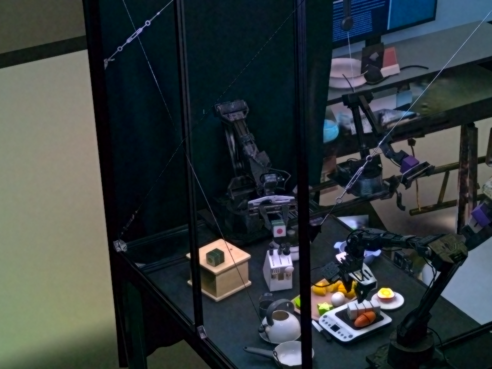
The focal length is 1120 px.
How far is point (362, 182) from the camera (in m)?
4.08
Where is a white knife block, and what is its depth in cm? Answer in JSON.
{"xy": [282, 277], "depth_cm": 356.7}
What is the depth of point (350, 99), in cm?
397.8
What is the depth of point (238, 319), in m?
3.44
